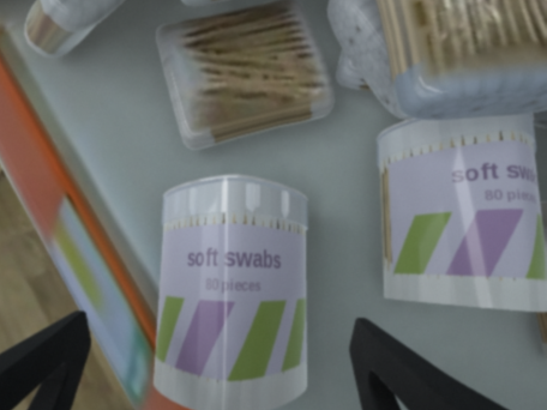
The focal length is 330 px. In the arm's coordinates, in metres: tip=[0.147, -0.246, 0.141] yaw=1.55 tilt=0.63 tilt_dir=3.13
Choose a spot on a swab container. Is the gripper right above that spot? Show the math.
Swab container: pixel (484, 257)
Spot straight below the gripper: (225, 313)
Offset right in the image ≈ 0.090 m
Offset up in the image ≈ 0.025 m
Image right, in the arm's axes = (cos(yaw), sin(yaw)) = (cos(1.55), sin(1.55)) = (0.021, 1.000)
Image up, in the arm's axes = (-sin(yaw), cos(yaw)) = (-1.000, 0.021)
Move = offset right * image right + offset up * image up = 0.090 * (0.021, 1.000) + 0.025 * (-1.000, 0.021) = (-0.023, 0.091) m
Target = tip + move = (0.147, -0.246) + (-0.023, 0.091) = (0.124, -0.155) m
Distance to move = sqrt((-0.023)^2 + 0.091^2) = 0.094 m
Lined up (within 0.02 m)? 0.094 >= 0.02, so no
